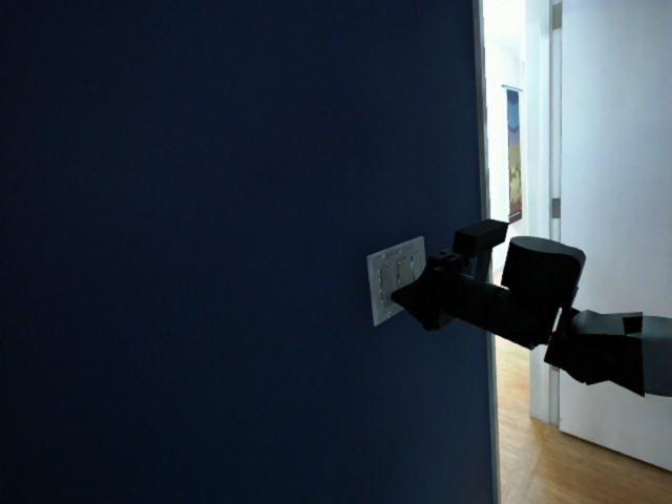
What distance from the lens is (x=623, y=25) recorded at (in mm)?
1151

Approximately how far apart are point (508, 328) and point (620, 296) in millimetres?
1349

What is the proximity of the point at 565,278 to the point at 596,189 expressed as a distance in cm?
128.1

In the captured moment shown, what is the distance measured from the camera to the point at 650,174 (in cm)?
119.2

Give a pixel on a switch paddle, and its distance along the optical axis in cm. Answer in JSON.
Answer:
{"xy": [386, 297], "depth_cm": 53.2}

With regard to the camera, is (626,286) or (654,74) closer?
(654,74)

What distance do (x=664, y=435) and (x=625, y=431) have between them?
0.405 feet

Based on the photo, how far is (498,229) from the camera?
1.305 ft

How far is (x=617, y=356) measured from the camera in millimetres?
308

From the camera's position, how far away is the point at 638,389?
30.3cm

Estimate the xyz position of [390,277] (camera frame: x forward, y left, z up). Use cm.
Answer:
(53.9, -8.7, -4.2)

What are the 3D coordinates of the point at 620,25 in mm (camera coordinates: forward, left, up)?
(1157, -983, 783)

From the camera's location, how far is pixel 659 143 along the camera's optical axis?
45.54 inches

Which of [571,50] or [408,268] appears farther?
[571,50]

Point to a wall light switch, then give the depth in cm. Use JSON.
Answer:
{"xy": [401, 253], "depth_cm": 56.3}

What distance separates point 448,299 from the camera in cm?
42.1

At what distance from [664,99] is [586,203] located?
1.303 ft

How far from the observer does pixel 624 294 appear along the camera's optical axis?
1.324 metres
